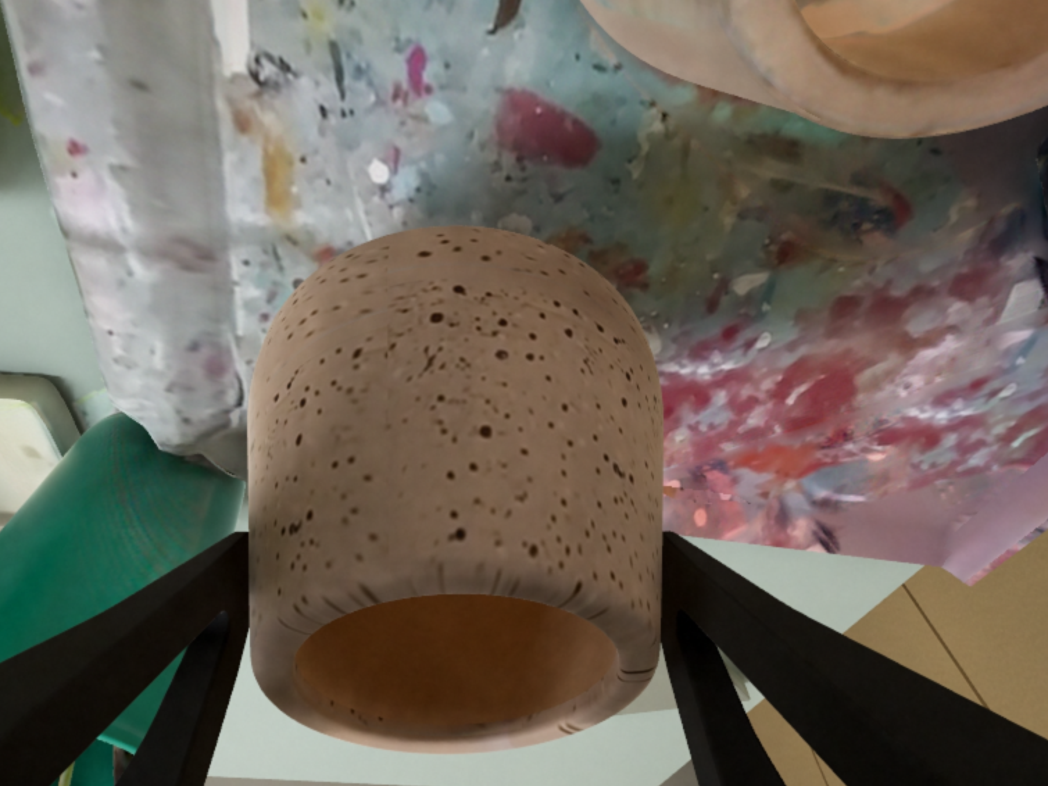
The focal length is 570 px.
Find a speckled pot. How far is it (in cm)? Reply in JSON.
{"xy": [386, 502], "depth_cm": 8.2}
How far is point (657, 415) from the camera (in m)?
0.119
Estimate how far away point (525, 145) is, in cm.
17.2
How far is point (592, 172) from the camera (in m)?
0.178
